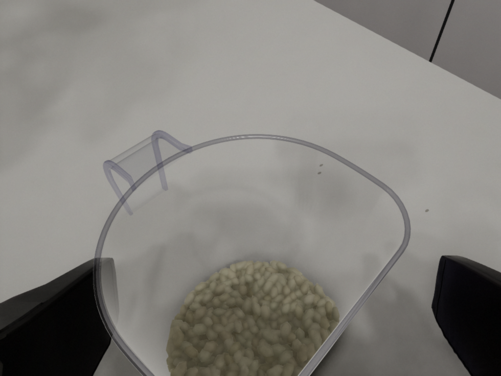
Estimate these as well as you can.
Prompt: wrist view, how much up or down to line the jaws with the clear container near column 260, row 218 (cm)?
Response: up by 1.4

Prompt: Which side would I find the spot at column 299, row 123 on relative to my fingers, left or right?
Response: right

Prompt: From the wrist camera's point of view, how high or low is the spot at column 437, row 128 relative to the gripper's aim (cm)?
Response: up by 3.0

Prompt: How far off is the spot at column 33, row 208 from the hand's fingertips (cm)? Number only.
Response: 13.9

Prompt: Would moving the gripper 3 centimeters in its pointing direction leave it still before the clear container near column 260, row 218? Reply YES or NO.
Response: NO

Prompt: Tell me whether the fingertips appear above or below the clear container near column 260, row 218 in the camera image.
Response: below

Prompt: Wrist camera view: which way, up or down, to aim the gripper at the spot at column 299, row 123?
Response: up

